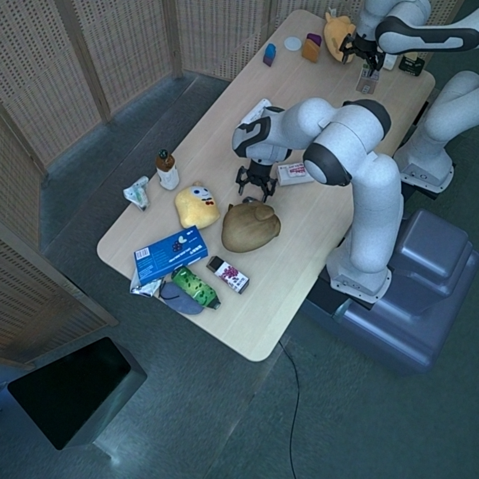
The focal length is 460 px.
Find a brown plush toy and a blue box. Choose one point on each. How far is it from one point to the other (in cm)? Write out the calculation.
Brown plush toy: at (255, 220), depth ≈ 144.3 cm
Blue box: at (165, 252), depth ≈ 147.5 cm
Gap across the image ≈ 30.4 cm
Depth gap = 147.5 − 144.3 = 3.2 cm
Total distance = √(gap across the image² + depth gap²) = √(30.4² + 3.2²) = 30.6 cm
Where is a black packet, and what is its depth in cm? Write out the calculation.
Location: (410, 64)
Opposite edges: (402, 58), (423, 67)
Size in pixels = √((423 − 402)² + (67 − 58)²) = 23 px
Physical size ≈ 9.3 cm
Depth = focal length × physical size ÷ size in pixels = 460 × 9.3 ÷ 23 = 186.0 cm
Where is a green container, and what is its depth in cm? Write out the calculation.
Location: (203, 297)
Opposite edges: (174, 269), (215, 304)
Size in pixels = √((215 − 174)² + (304 − 269)²) = 54 px
Physical size ≈ 17.3 cm
Depth = focal length × physical size ÷ size in pixels = 460 × 17.3 ÷ 54 = 147.4 cm
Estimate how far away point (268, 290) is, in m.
1.534
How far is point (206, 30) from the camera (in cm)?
238.0
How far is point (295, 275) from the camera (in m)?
1.556
